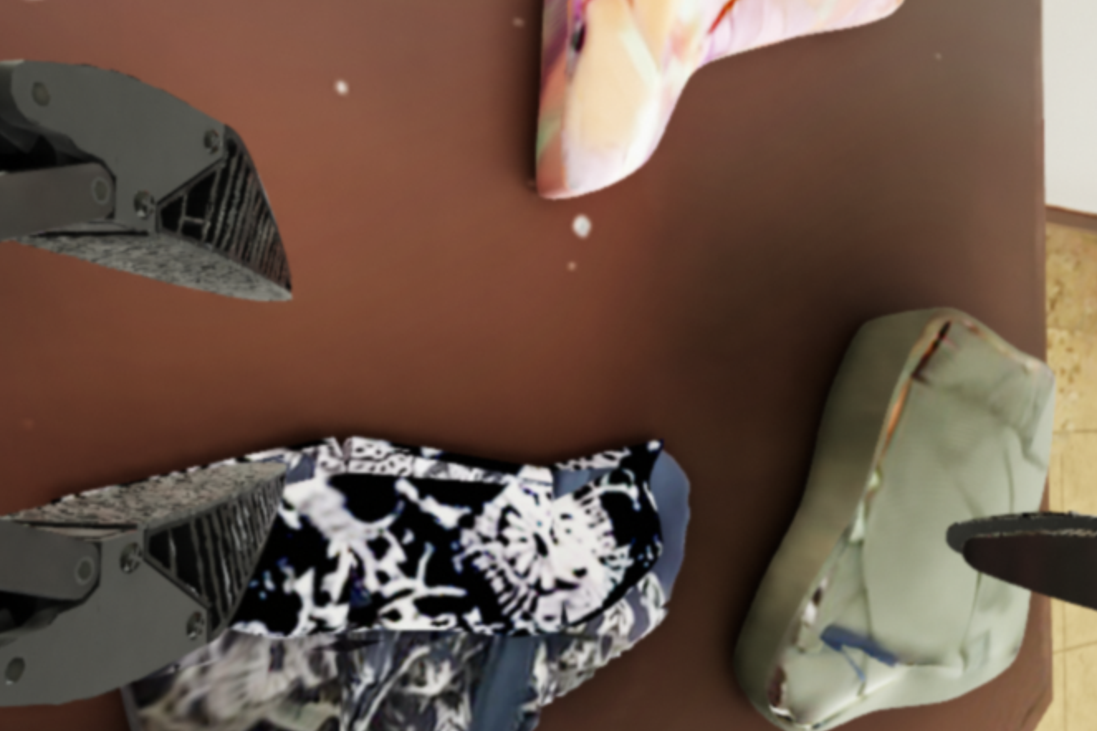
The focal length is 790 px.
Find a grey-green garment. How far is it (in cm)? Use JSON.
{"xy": [899, 397], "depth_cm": 48.6}
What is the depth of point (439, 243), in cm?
41.5
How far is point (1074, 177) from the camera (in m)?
1.696
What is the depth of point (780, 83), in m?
0.534
